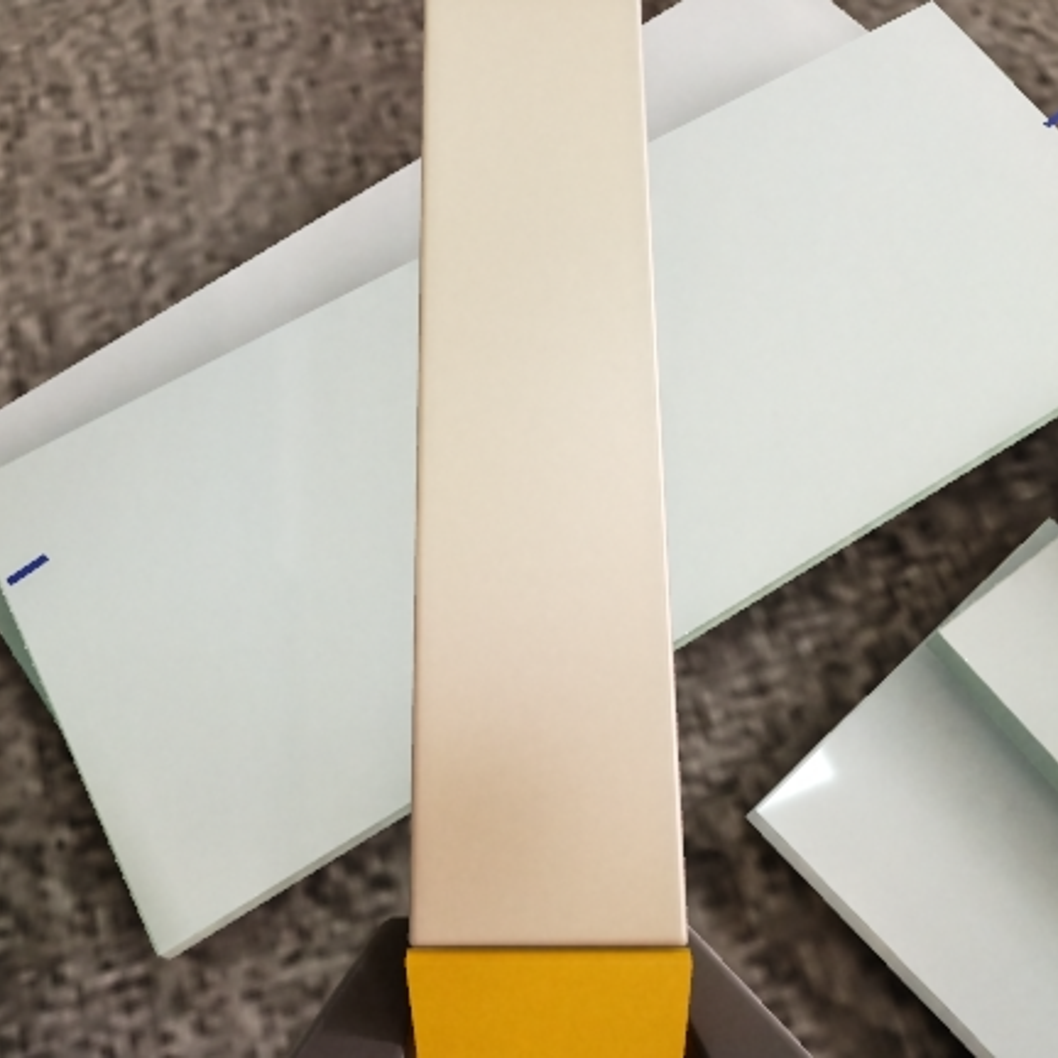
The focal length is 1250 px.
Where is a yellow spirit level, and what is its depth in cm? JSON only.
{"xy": [500, 557], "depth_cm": 8.1}
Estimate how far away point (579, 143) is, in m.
0.09
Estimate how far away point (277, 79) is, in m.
0.20
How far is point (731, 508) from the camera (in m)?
0.15
